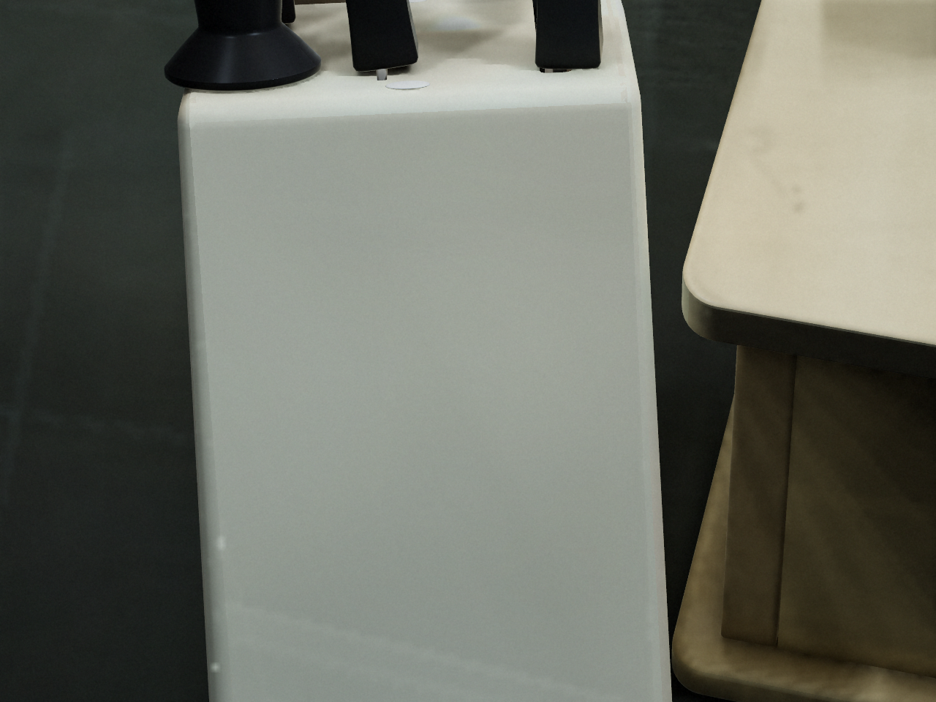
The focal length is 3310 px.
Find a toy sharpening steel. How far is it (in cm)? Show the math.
Location: (247, 38)
Opposite edges: (181, 45), (308, 45)
Apparent span = 308 - 181 = 127 px
Actual span ≈ 1.9 cm
Distance = focal length * actual span / apparent span = 3310 * 1.9 / 127 = 49.5 cm
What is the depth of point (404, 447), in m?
0.511
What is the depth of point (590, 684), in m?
0.524
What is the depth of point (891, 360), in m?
0.501
